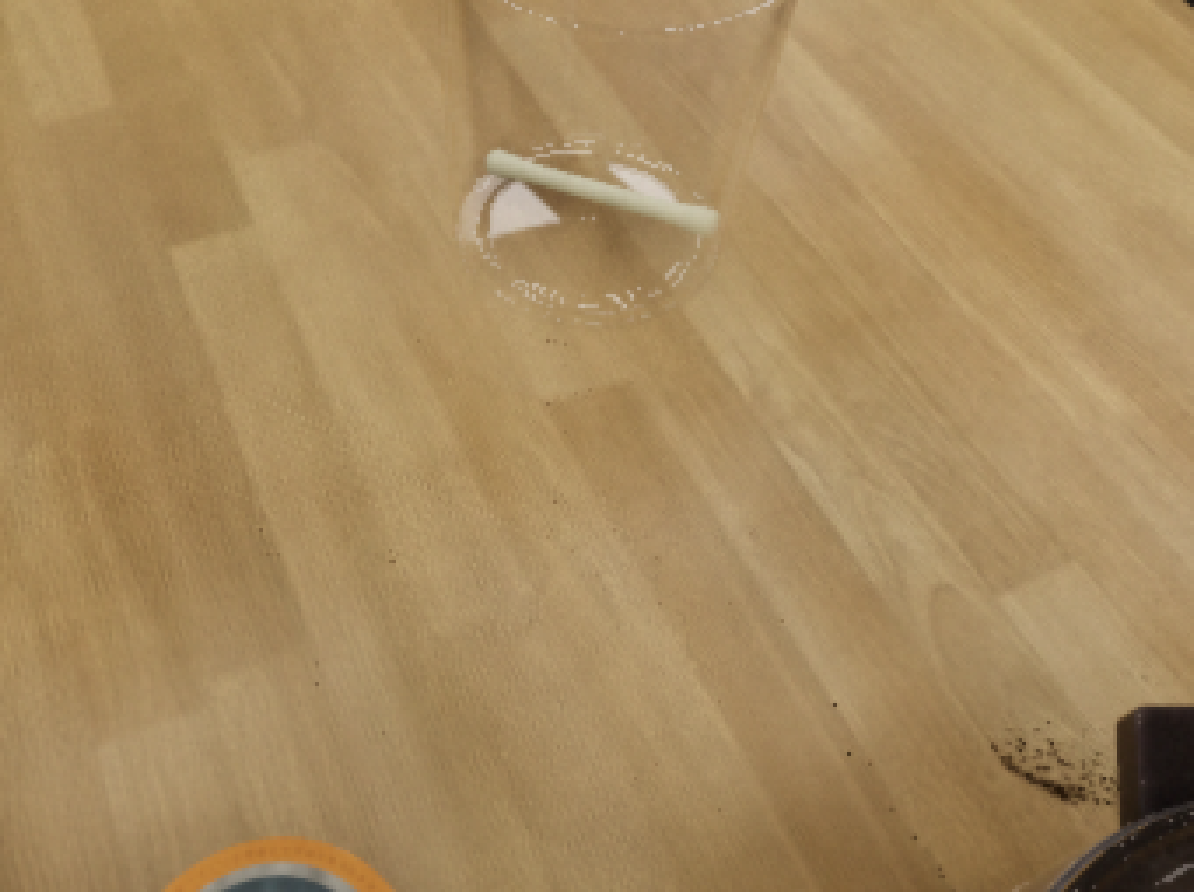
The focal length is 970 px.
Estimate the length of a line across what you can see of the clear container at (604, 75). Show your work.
Actual span ≈ 8.1 cm
Opposite edges: (442, 76), (777, 76)
Apparent span = 777 - 442 = 335 px
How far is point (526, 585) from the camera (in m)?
0.243
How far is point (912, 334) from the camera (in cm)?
28.9
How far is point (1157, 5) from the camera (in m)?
0.379
